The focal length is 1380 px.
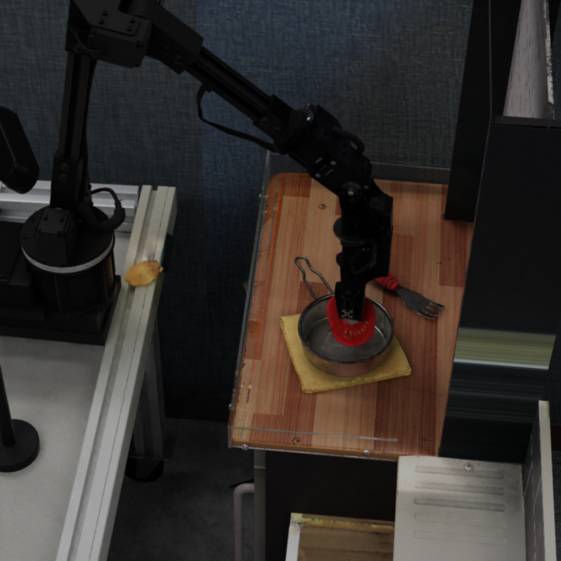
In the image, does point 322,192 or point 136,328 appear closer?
point 136,328

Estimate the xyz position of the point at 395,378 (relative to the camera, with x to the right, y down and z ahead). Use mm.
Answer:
(118, 101, 1421)

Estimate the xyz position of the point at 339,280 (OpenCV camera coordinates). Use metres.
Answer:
(0.065, 0.000, 1.518)

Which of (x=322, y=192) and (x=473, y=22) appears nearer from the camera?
(x=473, y=22)

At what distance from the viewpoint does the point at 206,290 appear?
1896 millimetres

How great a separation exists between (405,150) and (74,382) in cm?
50.4

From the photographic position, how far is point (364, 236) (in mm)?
1311

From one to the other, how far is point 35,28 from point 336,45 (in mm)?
350

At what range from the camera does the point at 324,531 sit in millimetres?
1433

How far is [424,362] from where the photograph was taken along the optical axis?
143.7cm

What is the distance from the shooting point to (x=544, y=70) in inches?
43.93

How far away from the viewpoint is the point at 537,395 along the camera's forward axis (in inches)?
50.07

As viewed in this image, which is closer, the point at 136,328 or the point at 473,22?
the point at 473,22

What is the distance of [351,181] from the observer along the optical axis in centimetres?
126.9

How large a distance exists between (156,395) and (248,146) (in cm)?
37.3

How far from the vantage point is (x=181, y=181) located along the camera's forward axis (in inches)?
69.11

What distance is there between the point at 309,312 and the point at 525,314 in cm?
30.8

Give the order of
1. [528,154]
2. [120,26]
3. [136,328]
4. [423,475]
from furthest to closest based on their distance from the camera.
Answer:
1. [136,328]
2. [423,475]
3. [120,26]
4. [528,154]

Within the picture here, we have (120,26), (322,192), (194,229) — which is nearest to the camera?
(120,26)

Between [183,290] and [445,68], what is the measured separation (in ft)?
1.696

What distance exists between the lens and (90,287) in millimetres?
1409

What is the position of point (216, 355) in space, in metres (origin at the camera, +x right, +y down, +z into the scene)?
(-0.092, 0.109, 1.993)

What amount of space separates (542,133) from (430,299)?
469 millimetres
